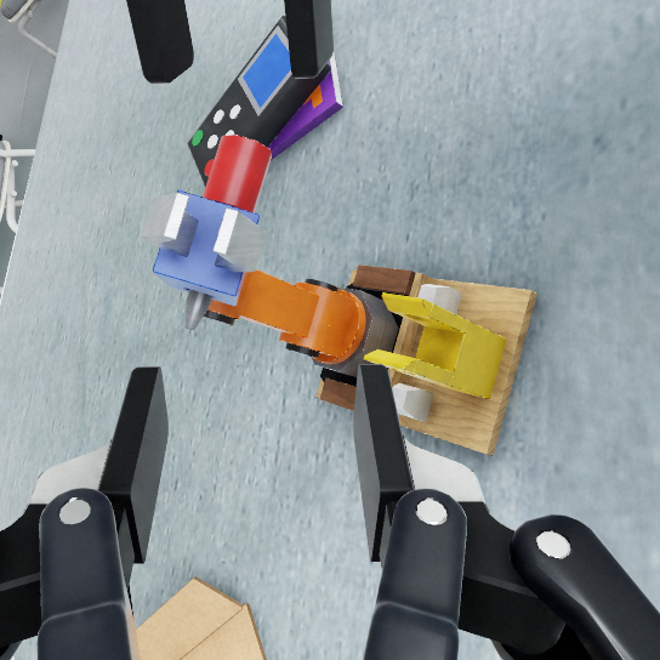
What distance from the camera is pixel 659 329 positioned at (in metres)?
0.259

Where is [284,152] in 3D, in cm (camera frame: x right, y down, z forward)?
(-3.1, -11.8, 43.9)

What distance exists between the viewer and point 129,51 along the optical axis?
0.650 m

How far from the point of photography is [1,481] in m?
0.606

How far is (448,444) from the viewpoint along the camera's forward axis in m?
0.306

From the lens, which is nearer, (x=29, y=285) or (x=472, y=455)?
(x=472, y=455)

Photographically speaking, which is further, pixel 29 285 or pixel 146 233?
pixel 29 285

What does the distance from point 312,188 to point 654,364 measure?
0.739ft

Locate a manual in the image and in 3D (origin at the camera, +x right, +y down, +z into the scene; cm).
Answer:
(296,127), at (-2.2, -12.9, 42.4)

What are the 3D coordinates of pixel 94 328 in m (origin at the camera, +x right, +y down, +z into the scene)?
(-0.203, -0.002, 0.557)

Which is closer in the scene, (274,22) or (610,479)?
(610,479)

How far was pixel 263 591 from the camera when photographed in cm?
35.7

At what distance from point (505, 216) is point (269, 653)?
247 mm

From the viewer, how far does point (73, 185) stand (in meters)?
0.663

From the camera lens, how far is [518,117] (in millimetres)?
324

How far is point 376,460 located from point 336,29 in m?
0.380

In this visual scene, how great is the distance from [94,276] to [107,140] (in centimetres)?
14.7

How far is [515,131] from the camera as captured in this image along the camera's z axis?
0.323 metres
